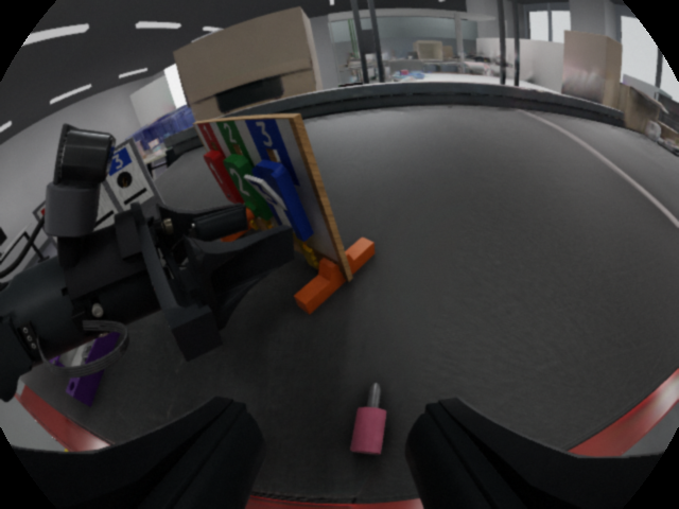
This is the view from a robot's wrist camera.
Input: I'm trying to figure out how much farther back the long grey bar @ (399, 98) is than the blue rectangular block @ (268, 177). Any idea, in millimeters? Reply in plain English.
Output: 570 mm behind.
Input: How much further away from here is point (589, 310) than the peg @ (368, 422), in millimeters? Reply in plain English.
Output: Around 31 mm, I think.
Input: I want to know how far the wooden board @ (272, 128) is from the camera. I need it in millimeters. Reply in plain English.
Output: Roughly 153 mm.
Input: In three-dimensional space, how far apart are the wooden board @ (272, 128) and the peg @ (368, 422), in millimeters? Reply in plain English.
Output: Somewhere around 196 mm.
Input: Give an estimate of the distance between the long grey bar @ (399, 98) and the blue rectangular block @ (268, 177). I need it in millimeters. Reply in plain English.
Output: roughly 778 mm
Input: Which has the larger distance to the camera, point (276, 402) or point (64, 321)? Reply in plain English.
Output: I think point (276, 402).
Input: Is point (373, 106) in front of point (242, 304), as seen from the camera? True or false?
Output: False.
